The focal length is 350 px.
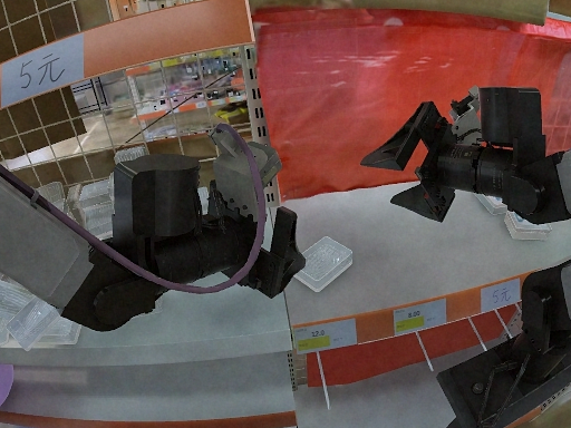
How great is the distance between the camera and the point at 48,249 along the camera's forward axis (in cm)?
20.0

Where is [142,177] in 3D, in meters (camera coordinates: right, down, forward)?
(-0.109, -0.028, 0.254)

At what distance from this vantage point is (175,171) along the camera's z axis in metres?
0.266

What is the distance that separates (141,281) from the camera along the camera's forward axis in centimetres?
26.0

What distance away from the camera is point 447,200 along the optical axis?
43.1 cm

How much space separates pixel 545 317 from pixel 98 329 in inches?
15.84

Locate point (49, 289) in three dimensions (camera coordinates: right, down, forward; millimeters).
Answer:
(-164, 52, 205)

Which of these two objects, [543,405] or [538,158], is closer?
[538,158]

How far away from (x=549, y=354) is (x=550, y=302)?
69 millimetres

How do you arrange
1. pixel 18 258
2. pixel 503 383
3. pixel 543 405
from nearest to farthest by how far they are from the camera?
1. pixel 18 258
2. pixel 503 383
3. pixel 543 405

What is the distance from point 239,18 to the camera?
206 mm

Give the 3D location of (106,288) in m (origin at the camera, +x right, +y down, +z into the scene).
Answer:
(-0.135, 0.056, 0.240)

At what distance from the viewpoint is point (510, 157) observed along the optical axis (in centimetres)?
32.7

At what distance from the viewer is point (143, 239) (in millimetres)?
266

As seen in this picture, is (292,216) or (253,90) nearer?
(292,216)

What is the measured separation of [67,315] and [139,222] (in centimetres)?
9.5

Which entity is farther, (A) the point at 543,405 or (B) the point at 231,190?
(A) the point at 543,405

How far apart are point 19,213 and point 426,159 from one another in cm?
41.0

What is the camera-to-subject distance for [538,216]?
27.7cm

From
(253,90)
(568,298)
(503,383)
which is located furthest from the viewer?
(253,90)

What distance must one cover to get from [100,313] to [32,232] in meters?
0.085

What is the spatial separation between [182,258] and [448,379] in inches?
12.62

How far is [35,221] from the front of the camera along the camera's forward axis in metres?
0.190
